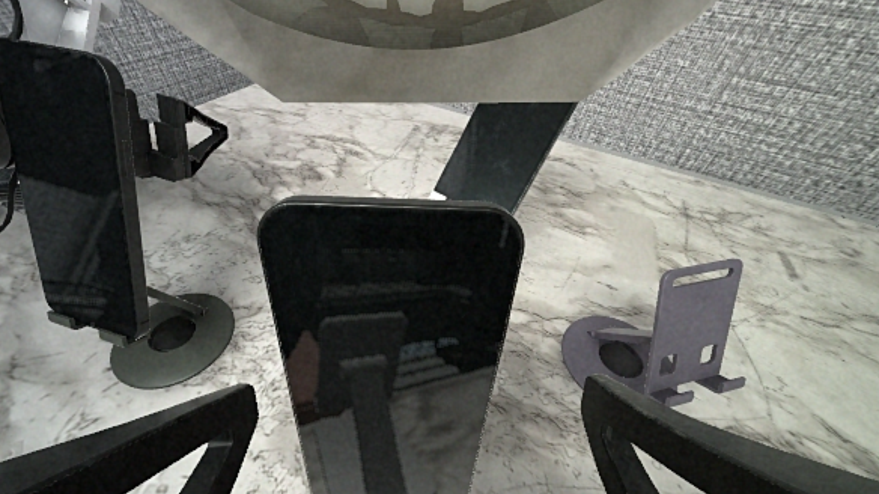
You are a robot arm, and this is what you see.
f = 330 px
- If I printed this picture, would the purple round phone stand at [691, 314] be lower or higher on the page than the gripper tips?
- Higher.
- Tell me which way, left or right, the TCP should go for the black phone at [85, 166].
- Left.
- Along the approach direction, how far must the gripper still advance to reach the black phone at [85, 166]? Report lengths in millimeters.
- Approx. 88 mm.
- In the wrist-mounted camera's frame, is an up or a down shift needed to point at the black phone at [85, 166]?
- Up.
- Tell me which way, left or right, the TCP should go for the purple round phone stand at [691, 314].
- Right.
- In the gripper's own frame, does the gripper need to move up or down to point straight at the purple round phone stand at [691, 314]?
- Down.
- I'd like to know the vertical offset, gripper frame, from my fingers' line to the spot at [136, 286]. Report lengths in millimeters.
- Up 7 mm.
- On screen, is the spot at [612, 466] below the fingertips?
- Yes.
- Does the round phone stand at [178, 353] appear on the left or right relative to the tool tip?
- Left.
